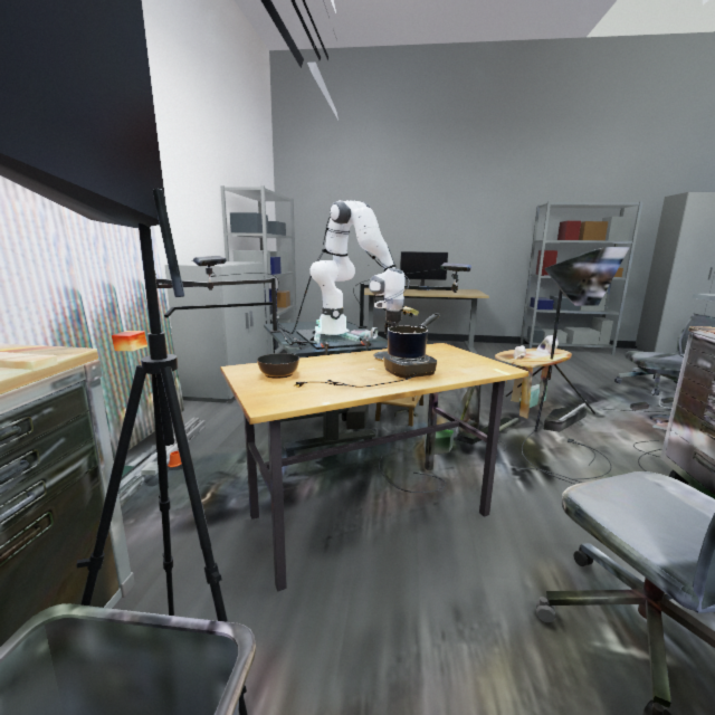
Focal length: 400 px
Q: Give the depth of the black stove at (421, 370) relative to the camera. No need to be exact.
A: Approximately 1.6 m
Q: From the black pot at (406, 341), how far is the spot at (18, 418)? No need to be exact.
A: Approximately 1.2 m
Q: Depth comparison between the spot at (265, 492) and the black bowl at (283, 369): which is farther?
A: The spot at (265, 492)
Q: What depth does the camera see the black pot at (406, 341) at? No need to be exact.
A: Approximately 1.6 m
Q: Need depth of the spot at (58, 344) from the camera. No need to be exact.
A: Approximately 1.9 m
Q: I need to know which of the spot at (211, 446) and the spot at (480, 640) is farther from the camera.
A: The spot at (211, 446)
